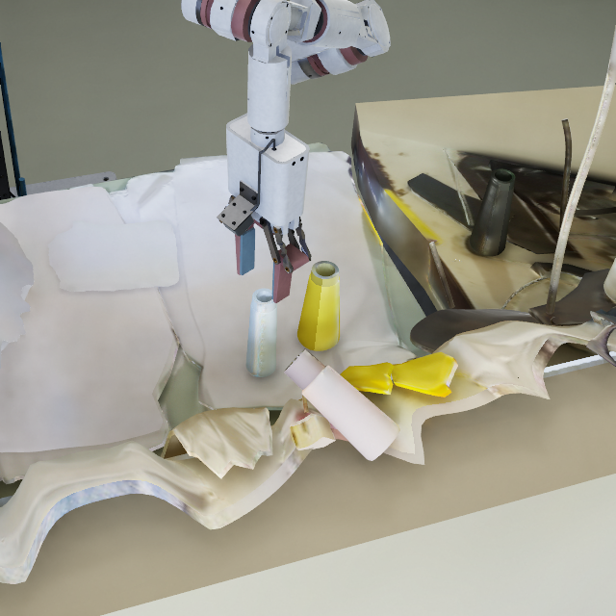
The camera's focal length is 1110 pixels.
depth of the yellow thread cone located at (316, 332)
(in m) Digits only. -> 1.34
Need to know the nearer one: point (35, 230) or the yellow cloth located at (439, 378). -> yellow cloth located at (439, 378)
What depth would a depth sensor at the camera report for the white fabric panel located at (98, 269) in m? Digits only. -> 1.43
